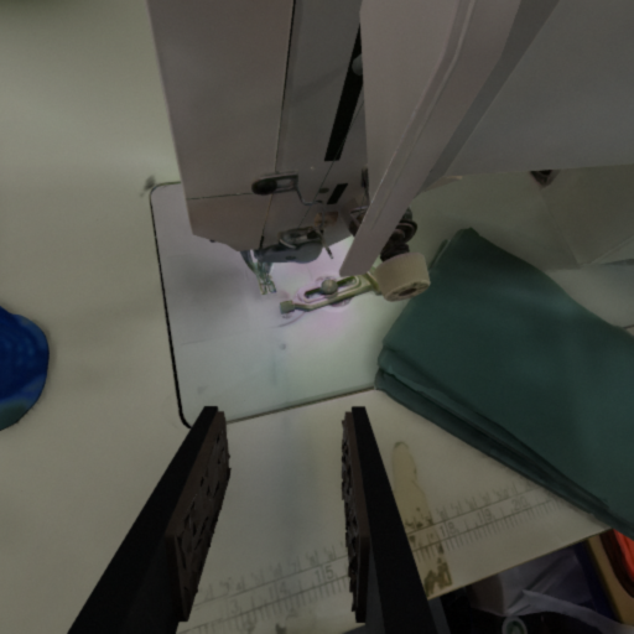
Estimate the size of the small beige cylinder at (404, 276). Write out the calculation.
Physical span ≈ 1.9 cm
Endpoints: (379, 286), (427, 267)
Apparent span = sqrt((427 - 379)^2 + (286 - 267)^2) = 52 px
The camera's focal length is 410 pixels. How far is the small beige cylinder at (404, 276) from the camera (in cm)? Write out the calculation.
Distance = focal length * physical span / apparent span = 410 * 1.9 / 52 = 15.0 cm
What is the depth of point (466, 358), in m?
0.274
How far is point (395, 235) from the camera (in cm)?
16.0
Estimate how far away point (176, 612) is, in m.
0.084
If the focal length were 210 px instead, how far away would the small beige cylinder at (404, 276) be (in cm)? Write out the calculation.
Distance = focal length * physical span / apparent span = 210 * 1.9 / 52 = 7.7 cm
